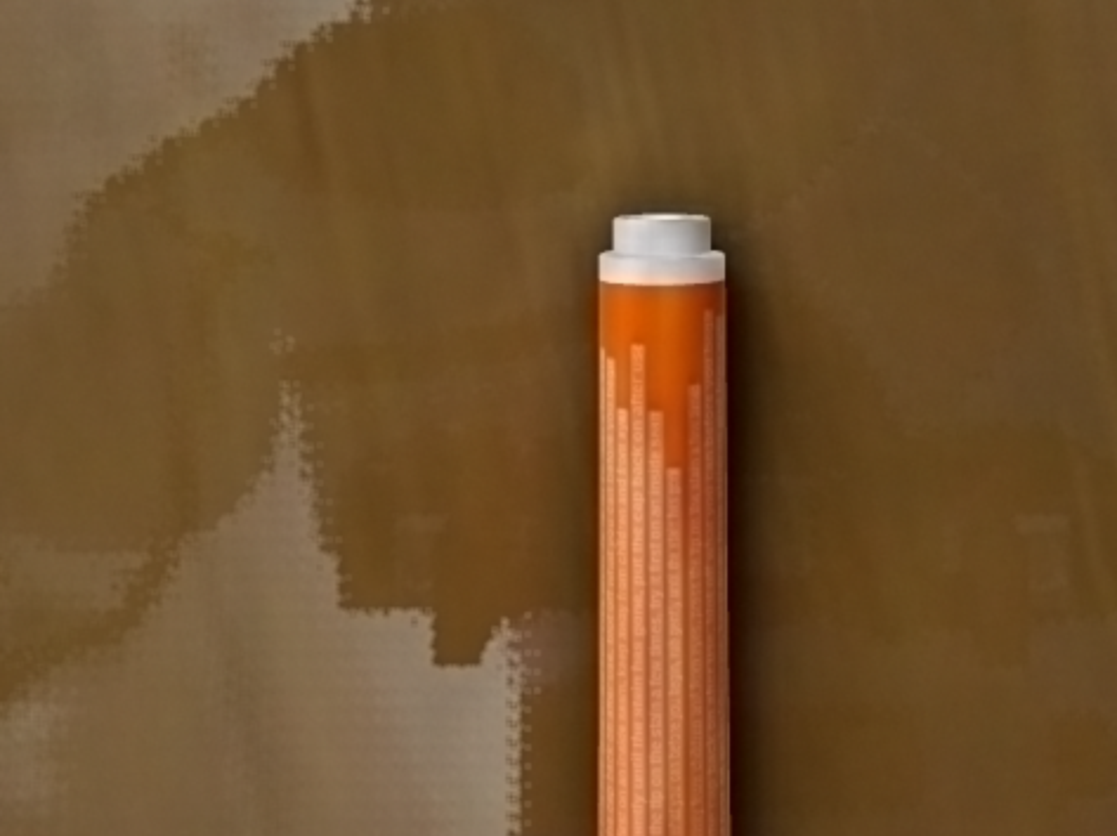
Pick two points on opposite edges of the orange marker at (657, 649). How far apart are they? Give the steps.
Real size ≈ 1.6 cm
Edges: (599, 649), (726, 649)
Size in pixels = 726 - 599 = 127 px
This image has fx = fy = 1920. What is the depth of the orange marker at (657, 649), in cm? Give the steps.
Distance = focal length * real size / size in pixels = 1920 * 1.6 / 127 = 24.2 cm
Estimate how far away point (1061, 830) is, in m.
0.251
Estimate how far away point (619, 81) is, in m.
0.246
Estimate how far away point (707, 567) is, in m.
0.235
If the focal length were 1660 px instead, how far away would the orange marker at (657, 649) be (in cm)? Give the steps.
Distance = focal length * real size / size in pixels = 1660 * 1.6 / 127 = 20.9 cm
